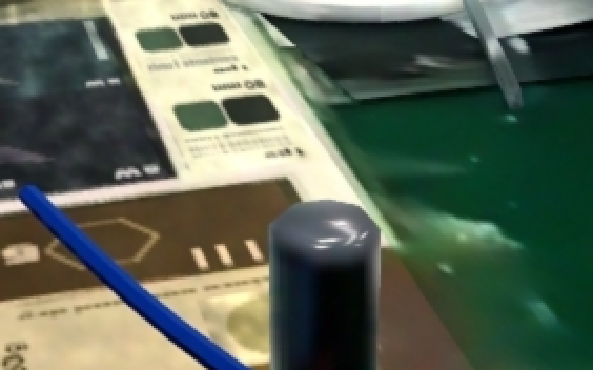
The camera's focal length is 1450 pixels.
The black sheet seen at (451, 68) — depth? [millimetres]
895 mm
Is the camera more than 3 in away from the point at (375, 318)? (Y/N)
Y
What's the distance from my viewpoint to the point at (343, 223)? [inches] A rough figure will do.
4 in
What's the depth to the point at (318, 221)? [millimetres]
100 mm
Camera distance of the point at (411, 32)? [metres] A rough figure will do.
0.95 m
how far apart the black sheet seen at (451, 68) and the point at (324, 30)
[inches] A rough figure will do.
4 in
